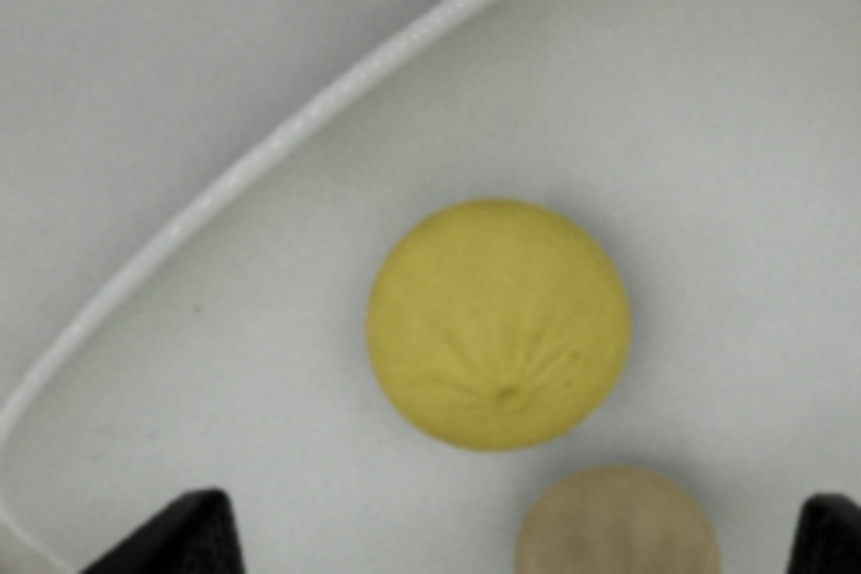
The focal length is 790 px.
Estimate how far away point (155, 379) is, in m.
0.18
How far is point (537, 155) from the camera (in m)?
0.16
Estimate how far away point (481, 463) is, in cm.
20.4
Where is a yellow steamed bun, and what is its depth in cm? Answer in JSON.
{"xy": [509, 337], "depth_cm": 14.2}
